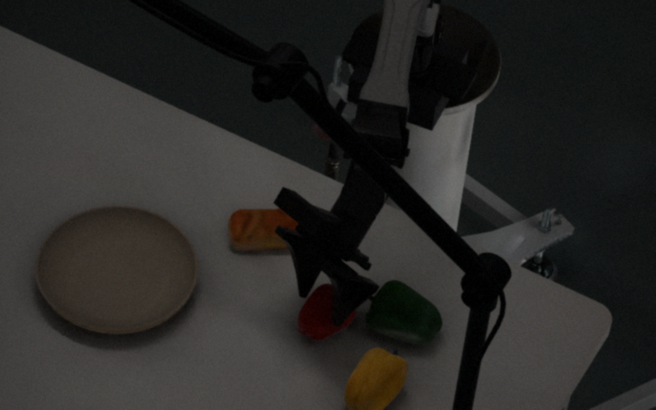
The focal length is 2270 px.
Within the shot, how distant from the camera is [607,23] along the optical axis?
4.729 m

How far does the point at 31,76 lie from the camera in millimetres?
3374

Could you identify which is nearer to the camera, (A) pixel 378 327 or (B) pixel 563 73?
(A) pixel 378 327

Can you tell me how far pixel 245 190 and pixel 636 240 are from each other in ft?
4.254

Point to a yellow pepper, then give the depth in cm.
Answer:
(381,377), 296.7 cm

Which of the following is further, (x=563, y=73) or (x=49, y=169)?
(x=563, y=73)

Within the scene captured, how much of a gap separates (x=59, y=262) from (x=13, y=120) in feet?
0.934

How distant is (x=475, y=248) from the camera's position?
10.521 ft

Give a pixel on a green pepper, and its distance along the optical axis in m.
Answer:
[397, 318], 3.044 m

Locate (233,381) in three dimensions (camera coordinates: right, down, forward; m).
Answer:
(-0.126, 0.235, 3.024)

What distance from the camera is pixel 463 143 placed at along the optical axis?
3.624 metres

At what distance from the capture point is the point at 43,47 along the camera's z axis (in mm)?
3416

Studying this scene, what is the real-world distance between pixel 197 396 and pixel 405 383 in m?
0.278

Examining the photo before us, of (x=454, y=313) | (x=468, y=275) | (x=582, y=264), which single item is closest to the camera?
(x=468, y=275)

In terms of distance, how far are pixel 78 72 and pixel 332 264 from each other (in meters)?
0.642

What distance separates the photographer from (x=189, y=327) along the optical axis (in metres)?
3.079

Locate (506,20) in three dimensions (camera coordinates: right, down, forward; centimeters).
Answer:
(37.1, -38.4, 471.6)

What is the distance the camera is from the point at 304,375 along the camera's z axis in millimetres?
3038

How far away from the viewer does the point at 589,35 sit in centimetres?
470.2

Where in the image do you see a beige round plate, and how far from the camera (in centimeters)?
(90, 272), 312.5 centimeters
